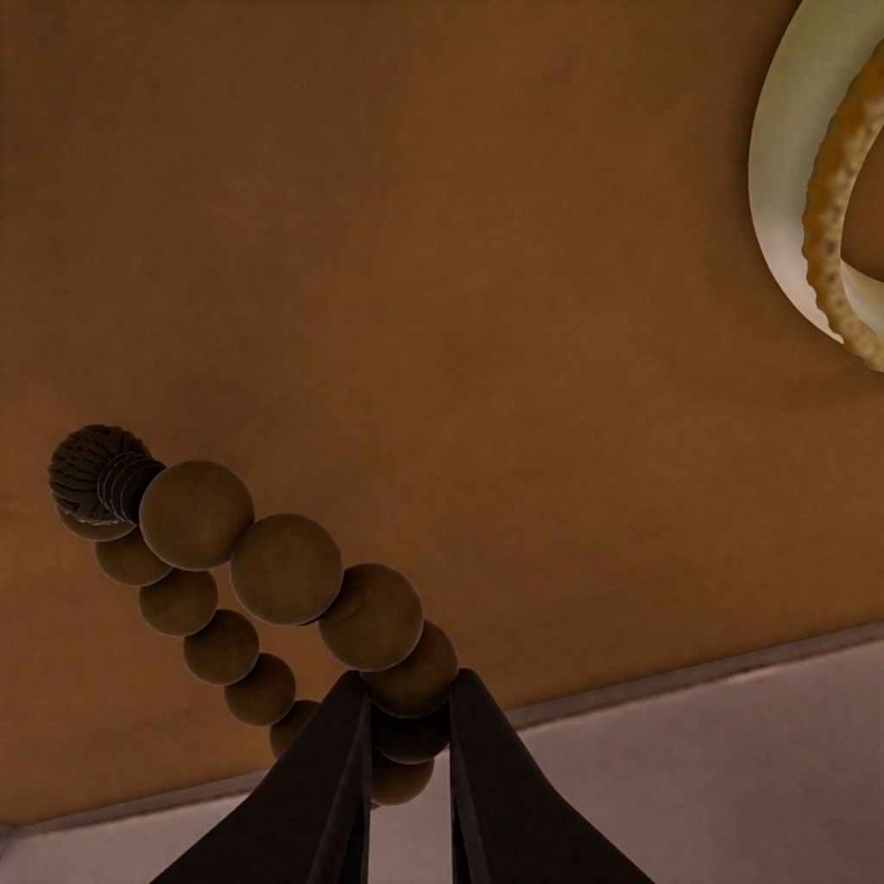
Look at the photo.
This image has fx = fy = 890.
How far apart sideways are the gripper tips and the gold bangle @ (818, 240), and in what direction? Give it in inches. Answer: right by 2.1 in
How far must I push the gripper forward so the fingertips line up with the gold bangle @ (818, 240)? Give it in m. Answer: 0.023 m
